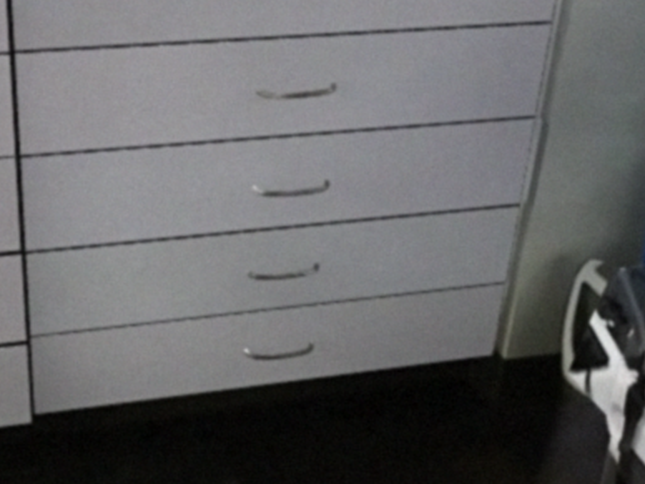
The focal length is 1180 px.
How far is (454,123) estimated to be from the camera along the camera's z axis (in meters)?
1.760

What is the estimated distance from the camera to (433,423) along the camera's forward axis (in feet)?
6.566

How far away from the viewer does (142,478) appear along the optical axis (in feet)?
5.921

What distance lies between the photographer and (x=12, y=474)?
1783mm

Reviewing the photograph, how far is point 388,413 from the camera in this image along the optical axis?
2.016m
